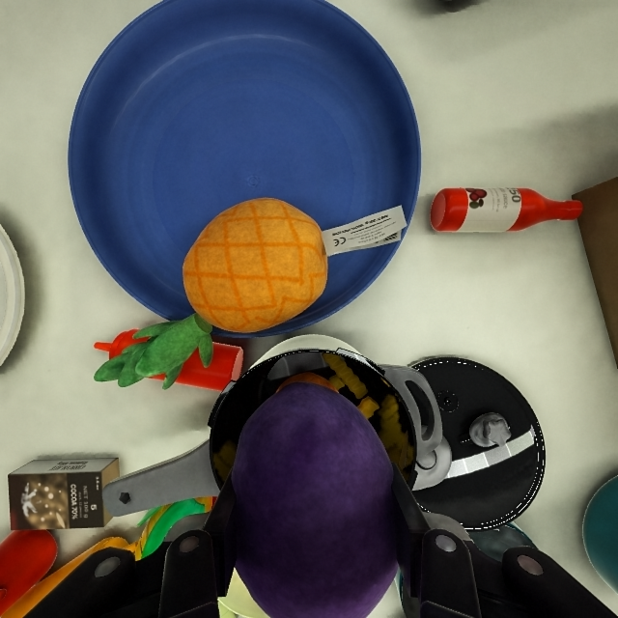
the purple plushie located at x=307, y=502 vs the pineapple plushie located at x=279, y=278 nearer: the purple plushie
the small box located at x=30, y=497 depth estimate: 0.219 m
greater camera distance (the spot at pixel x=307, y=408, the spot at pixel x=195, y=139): the spot at pixel x=195, y=139
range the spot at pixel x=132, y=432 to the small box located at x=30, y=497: 0.082 m
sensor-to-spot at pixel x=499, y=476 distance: 0.201 m
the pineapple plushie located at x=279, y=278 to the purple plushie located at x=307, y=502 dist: 0.103 m
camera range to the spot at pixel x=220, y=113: 0.228 m
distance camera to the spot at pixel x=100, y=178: 0.217 m
